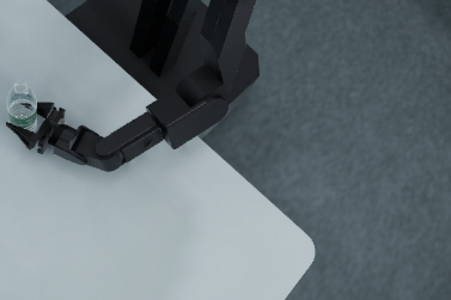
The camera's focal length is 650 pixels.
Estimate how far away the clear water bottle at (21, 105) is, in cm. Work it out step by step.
Physical size ≈ 6.1 cm
Edges: (7, 105), (37, 105)
Size in pixels = 37 - 7 = 30 px
Depth = focal length * physical size / size in pixels = 650 * 6.1 / 30 = 132.2 cm
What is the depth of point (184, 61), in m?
2.252
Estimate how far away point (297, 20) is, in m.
2.764
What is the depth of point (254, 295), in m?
1.515
